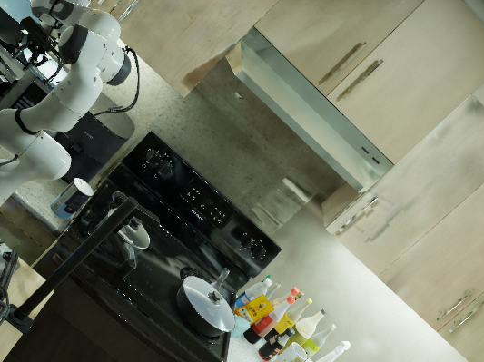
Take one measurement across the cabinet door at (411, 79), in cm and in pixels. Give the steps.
Physical span: about 59.7 cm
Opposite edges: (358, 129), (478, 18)
Apparent span = sqrt((478 - 358)^2 + (129 - 18)^2) = 163 px
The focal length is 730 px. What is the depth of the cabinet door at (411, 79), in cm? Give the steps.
Distance from the camera = focal length * physical span / apparent span = 730 * 59.7 / 163 = 267.4 cm
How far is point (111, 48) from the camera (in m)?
2.090
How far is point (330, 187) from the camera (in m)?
3.195
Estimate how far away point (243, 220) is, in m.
3.121
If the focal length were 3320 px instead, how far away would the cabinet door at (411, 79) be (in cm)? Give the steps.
Distance from the camera = focal length * physical span / apparent span = 3320 * 59.7 / 163 = 1216.0 cm
